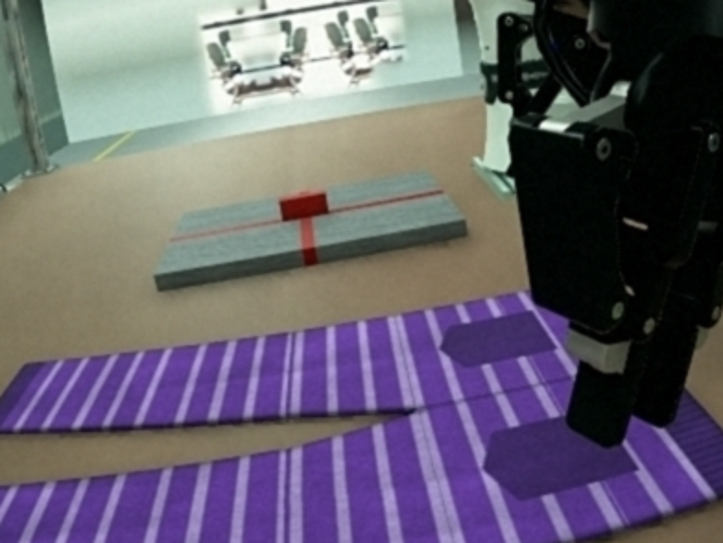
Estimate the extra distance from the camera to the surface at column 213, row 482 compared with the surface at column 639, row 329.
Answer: I'd say 222mm.
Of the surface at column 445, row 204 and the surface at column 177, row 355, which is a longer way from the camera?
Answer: The farther one is the surface at column 445, row 204.
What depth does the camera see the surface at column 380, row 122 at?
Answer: Roughly 1420mm from the viewpoint.
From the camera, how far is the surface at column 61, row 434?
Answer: That's 493mm.
